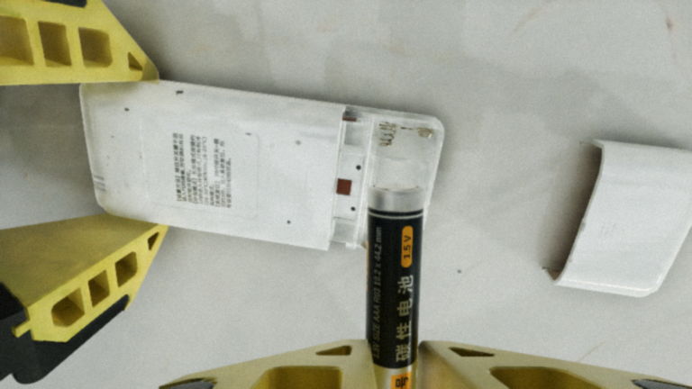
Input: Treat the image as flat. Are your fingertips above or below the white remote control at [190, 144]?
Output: below
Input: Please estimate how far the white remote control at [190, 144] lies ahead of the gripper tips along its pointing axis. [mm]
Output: 58 mm
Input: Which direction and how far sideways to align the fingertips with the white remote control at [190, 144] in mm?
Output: 62 mm left
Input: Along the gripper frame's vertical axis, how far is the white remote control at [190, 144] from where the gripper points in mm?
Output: 43 mm up
